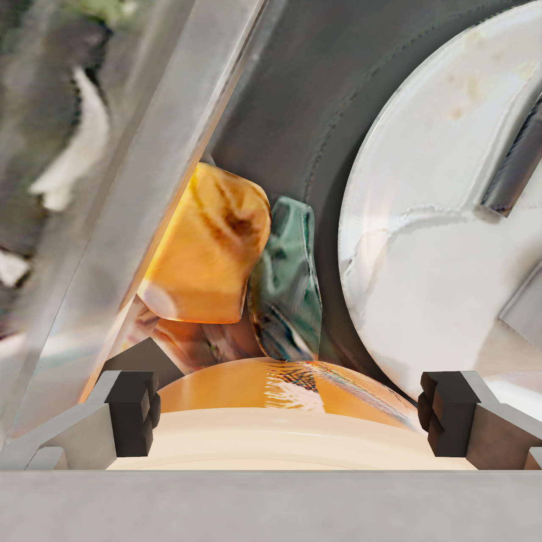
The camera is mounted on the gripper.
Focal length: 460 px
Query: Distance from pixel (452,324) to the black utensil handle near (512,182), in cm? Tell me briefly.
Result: The black utensil handle near (512,182) and pixel (452,324) sit about 9.6 cm from each other.
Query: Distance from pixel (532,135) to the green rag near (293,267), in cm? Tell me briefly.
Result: The green rag near (293,267) and pixel (532,135) sit about 15.8 cm from each other.
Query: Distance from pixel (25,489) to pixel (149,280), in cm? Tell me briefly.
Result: Pixel (149,280) and pixel (25,489) sit about 19.3 cm from each other.
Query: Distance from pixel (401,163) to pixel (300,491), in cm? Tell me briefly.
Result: Pixel (300,491) and pixel (401,163) sit about 23.0 cm from each other.
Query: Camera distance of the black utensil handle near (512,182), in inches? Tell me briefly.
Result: The distance from the camera to the black utensil handle near (512,182) is 10.8 in.
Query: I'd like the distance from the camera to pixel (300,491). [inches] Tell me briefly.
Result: The camera is separated from pixel (300,491) by 3.1 in.
